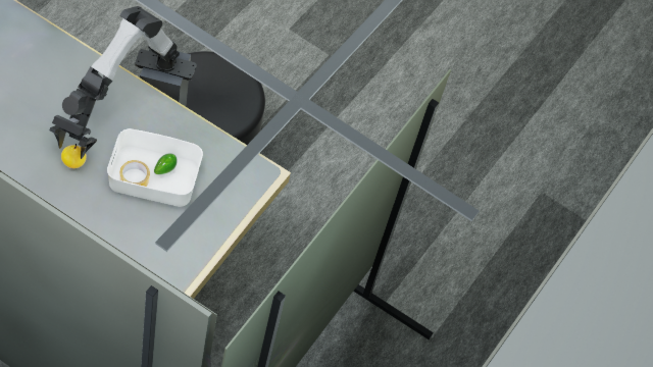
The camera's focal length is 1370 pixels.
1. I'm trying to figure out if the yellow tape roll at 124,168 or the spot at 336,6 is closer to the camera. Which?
yellow tape roll at 124,168
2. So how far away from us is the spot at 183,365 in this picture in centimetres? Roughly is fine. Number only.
394
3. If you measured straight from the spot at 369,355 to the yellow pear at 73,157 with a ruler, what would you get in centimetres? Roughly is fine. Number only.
139
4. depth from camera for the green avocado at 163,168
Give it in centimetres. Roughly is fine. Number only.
438
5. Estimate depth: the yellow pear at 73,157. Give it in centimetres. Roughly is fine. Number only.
433
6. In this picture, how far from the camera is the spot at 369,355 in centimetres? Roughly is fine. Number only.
505
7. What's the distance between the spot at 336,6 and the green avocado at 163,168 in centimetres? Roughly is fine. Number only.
180
